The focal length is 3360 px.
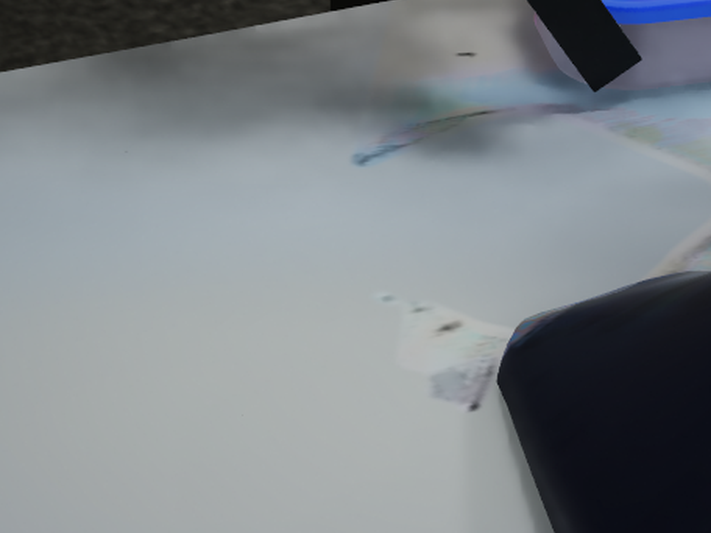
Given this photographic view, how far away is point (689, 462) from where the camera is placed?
3.328ft

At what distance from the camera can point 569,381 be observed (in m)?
1.101

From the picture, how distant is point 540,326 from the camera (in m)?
1.152

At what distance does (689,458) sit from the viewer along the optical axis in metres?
1.016

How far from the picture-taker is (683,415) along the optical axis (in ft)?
3.412

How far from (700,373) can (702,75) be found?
291 mm

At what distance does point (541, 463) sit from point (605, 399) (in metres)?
0.029

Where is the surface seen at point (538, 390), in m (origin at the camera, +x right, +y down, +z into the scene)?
(0.060, 0.041, 1.104)

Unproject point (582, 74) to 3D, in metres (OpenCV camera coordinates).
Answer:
(0.088, -0.075, 1.308)

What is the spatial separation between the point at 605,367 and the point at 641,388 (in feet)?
0.098

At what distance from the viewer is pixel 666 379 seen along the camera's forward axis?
3.501 feet

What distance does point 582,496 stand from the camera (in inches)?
40.65

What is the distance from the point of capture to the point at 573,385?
1.097m

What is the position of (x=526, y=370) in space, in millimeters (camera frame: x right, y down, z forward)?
(57, 35, 1121)

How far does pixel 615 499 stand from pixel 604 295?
0.170 metres

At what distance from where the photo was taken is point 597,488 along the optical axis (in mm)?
1031

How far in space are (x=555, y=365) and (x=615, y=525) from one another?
0.118 metres
